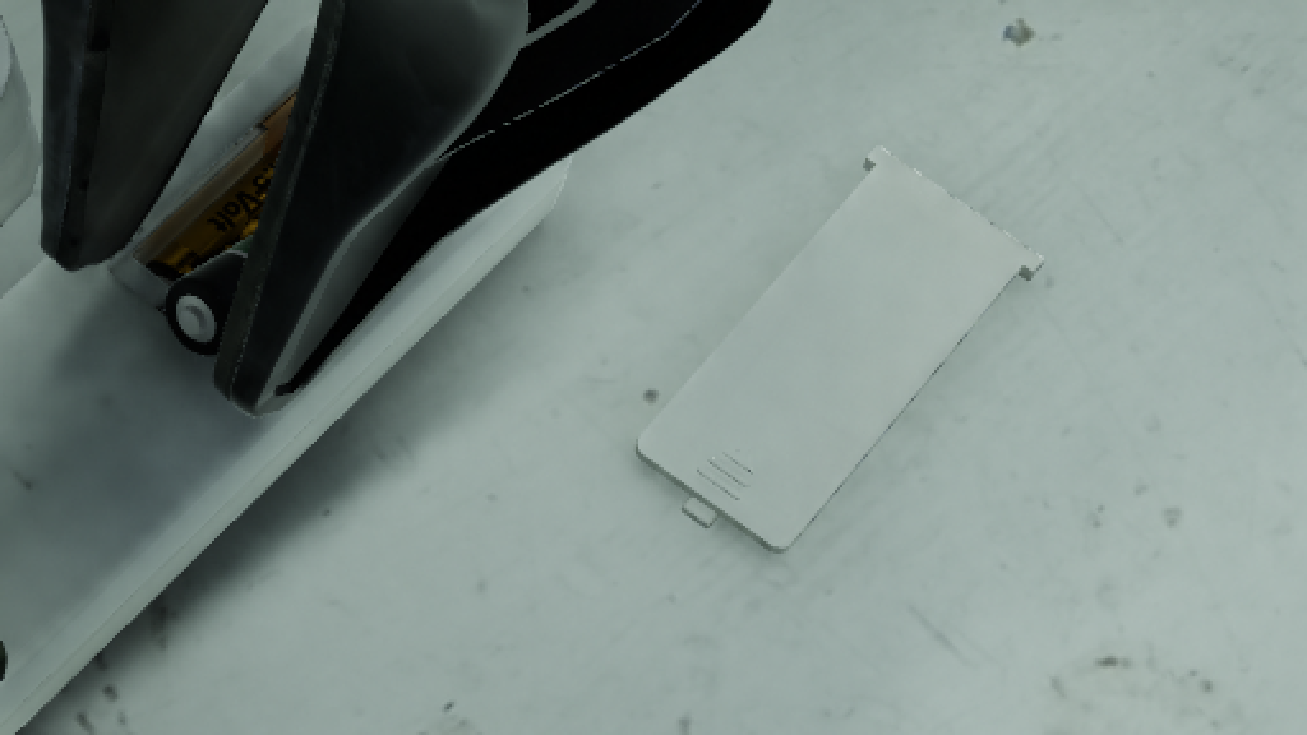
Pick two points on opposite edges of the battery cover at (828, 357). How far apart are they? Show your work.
Real size ≈ 2.4 cm
Endpoints: (758, 300), (900, 415)
Apparent size = √((900 - 758)² + (415 - 300)²) = 183 px
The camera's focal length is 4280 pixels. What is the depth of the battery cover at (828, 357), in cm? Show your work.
Distance from the camera = focal length · real size / apparent size = 4280 · 2.4 / 183 = 56.1 cm
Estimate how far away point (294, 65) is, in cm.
53.7
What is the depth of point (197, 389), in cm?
51.0
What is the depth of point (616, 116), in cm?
48.3
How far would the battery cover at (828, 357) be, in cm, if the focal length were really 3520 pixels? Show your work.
Distance from the camera = focal length · real size / apparent size = 3520 · 2.4 / 183 = 46.2 cm
